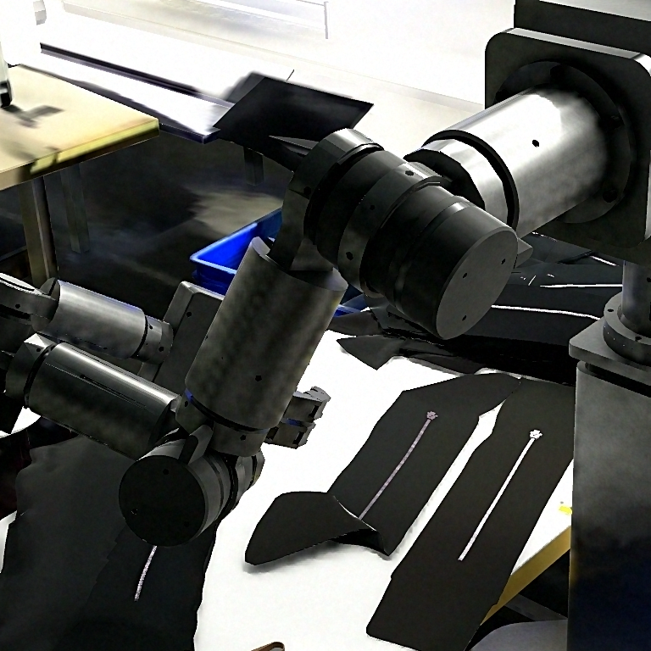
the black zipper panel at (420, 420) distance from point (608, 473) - 0.48 metres
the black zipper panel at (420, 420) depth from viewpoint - 1.94 metres
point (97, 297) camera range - 1.28 metres
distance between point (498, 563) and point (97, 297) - 0.63 metres
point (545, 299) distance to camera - 2.06 metres
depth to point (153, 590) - 1.63 metres
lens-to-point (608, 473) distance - 1.48 metres
